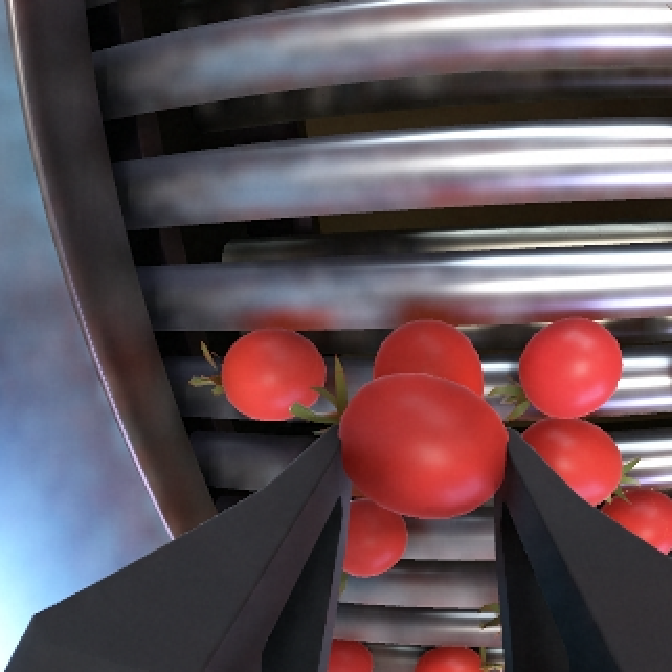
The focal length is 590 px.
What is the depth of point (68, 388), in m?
0.115
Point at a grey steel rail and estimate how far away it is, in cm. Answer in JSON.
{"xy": [114, 306], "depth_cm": 12.9}
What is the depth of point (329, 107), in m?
0.191
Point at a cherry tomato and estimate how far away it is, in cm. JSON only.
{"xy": [449, 463], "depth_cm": 9.2}
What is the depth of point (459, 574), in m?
0.195
